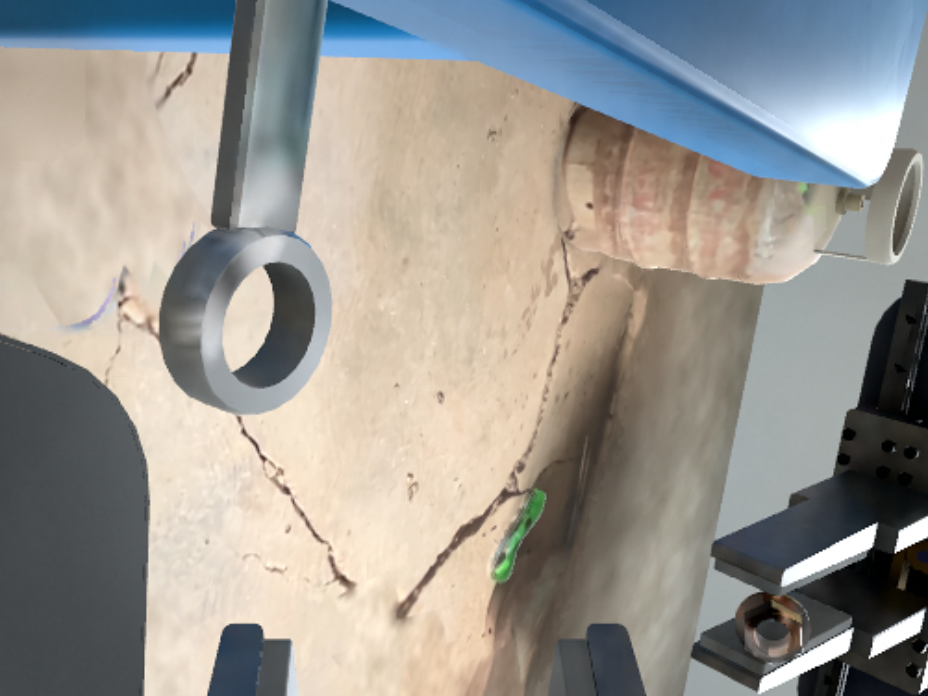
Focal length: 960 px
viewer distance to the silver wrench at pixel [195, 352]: 0.11 m
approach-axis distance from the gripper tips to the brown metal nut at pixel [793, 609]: 0.08 m
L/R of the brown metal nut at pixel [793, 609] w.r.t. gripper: right
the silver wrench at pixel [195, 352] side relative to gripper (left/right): left
